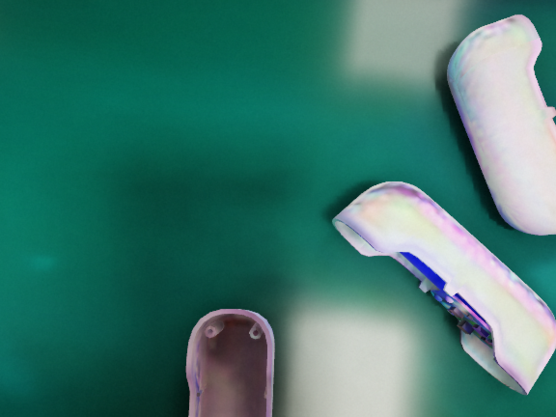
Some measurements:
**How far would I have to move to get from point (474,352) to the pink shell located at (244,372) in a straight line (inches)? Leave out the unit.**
3.6

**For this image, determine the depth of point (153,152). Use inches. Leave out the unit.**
6.7

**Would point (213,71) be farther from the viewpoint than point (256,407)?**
Yes

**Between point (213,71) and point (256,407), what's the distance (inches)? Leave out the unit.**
5.5

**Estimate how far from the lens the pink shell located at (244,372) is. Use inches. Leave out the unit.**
6.0

